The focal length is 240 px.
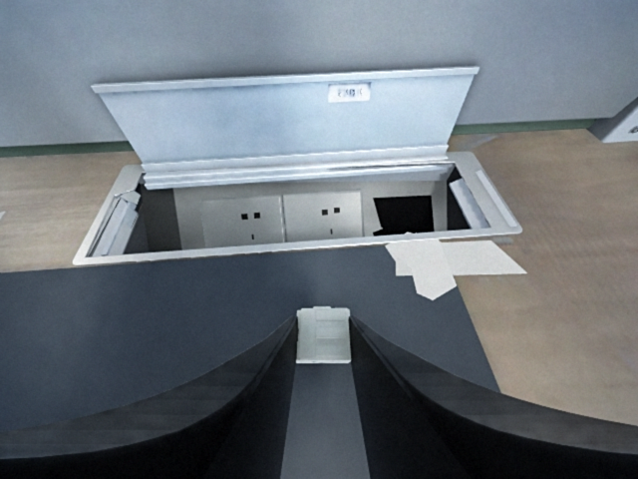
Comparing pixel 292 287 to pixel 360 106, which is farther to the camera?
pixel 360 106

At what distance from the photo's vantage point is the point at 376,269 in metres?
0.180

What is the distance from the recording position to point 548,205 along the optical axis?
0.215 meters

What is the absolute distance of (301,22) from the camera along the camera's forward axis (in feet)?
0.560

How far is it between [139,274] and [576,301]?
1.035 ft

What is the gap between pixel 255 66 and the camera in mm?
191

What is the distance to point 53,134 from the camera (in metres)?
0.226

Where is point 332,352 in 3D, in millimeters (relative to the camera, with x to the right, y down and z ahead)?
(6, 49, 103)

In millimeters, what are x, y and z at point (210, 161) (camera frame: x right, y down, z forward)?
(-106, -77, 235)

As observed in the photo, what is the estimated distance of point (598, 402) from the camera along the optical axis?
13.6 centimetres

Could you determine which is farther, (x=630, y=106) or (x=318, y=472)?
(x=630, y=106)

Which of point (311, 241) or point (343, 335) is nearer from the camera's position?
point (343, 335)

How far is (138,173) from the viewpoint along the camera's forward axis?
9.35 inches

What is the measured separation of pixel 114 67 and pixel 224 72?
0.083 m

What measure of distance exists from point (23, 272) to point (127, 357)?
0.389 ft

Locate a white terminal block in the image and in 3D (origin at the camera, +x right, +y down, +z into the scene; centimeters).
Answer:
[321,324], at (0.1, 3.9, 11.0)

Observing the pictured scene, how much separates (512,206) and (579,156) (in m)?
0.120

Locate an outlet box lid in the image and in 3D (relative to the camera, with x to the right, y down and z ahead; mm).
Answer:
(361, 102), at (37, -120, 210)

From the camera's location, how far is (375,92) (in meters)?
0.205
